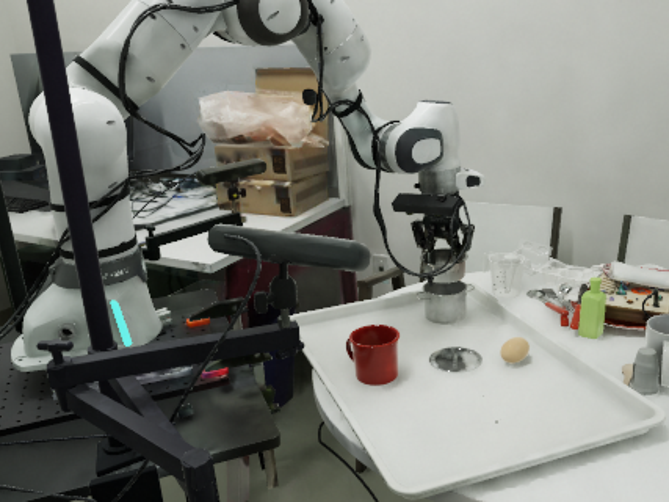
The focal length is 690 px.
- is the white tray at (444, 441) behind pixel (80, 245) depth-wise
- Yes.
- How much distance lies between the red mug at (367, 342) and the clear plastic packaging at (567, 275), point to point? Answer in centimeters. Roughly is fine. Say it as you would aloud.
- Fifty-nine centimetres.
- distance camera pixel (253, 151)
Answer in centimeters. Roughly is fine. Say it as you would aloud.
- Two hundred thirty-nine centimetres.
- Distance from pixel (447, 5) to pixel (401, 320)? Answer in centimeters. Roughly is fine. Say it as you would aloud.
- One hundred seventeen centimetres.
